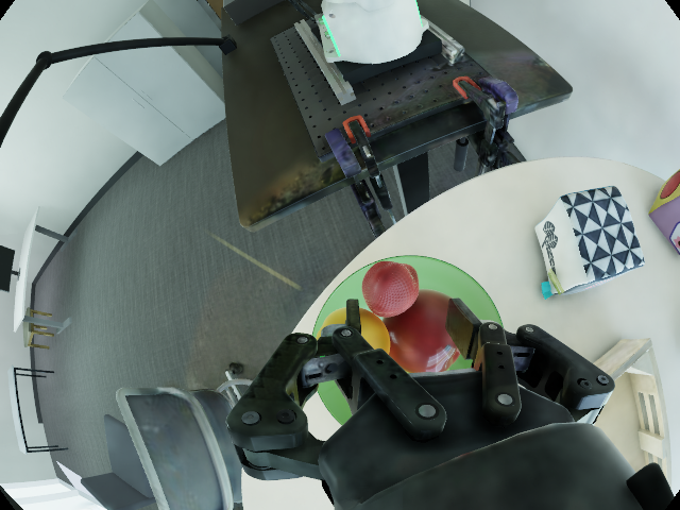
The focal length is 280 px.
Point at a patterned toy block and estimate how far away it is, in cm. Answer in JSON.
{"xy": [594, 233], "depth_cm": 17.2}
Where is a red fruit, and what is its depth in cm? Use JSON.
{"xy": [386, 293], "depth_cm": 19.5}
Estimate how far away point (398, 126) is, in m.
0.371
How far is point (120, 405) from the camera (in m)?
0.436
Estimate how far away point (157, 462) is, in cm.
42.2
